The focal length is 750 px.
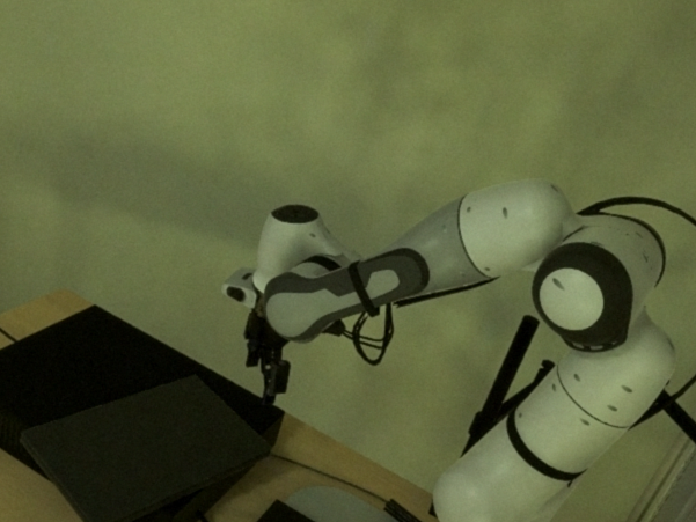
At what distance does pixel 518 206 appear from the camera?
0.850m

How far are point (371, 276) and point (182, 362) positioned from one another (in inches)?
26.48

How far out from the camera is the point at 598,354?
83.2 centimetres

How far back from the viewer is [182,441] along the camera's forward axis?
1.241m

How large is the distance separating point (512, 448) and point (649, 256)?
0.283 metres

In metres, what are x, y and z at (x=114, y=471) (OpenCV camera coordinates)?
(-0.361, 0.326, 1.140)

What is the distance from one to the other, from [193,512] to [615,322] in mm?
765

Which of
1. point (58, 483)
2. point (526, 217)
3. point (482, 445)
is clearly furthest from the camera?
point (58, 483)

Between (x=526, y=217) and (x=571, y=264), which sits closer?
(x=571, y=264)

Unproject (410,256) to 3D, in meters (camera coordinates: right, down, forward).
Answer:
(0.076, -0.005, 0.904)

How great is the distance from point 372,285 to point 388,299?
1.05 inches

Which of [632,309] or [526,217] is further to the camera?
[526,217]

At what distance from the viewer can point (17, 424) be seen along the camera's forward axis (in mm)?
1217

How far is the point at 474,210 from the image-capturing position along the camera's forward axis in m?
0.884

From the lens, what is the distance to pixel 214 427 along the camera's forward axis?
1.294 m

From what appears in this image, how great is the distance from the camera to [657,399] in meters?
1.539

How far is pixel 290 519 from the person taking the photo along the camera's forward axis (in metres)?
1.282
